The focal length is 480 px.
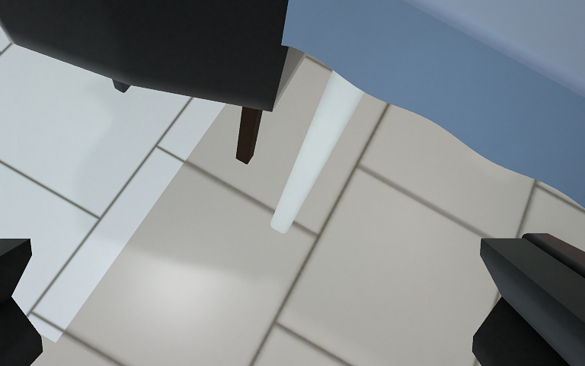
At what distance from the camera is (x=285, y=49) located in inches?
18.50

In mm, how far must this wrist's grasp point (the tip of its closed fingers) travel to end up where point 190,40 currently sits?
415

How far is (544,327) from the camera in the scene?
0.067 metres

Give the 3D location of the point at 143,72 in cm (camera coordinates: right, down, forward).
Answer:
(-16.4, -12.2, 53.4)

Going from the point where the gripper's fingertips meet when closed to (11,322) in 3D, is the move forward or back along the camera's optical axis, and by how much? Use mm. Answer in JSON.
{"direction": "back", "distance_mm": 17}

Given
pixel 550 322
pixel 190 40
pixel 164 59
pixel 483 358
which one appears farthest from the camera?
pixel 164 59

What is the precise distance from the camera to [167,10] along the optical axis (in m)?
0.437

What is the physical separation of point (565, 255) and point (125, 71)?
1.750 feet

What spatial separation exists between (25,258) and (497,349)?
0.264 feet

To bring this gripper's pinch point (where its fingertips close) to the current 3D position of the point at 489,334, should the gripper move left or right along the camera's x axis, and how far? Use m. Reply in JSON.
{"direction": "right", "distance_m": 0.040}

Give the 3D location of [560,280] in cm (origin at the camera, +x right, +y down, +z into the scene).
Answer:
(3.6, 1.3, 6.6)

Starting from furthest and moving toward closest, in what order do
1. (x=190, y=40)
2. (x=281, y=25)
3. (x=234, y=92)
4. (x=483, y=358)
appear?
1. (x=234, y=92)
2. (x=190, y=40)
3. (x=281, y=25)
4. (x=483, y=358)

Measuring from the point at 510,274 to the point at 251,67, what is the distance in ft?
1.498

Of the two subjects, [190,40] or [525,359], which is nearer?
[525,359]

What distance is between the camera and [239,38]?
462 mm

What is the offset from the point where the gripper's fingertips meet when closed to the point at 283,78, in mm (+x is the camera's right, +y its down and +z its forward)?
(-3, -133, 434)

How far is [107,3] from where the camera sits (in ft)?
1.438

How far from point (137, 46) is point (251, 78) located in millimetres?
120

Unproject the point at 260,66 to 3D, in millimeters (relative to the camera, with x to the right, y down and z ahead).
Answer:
(-33, -120, 500)

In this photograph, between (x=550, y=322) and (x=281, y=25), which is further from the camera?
(x=281, y=25)

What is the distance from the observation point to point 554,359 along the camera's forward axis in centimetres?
6.8

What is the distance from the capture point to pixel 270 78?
518 mm

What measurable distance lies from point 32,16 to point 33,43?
56 millimetres

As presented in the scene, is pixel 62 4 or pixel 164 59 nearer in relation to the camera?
pixel 62 4

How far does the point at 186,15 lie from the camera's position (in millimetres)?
441

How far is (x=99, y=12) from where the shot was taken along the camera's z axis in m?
0.454
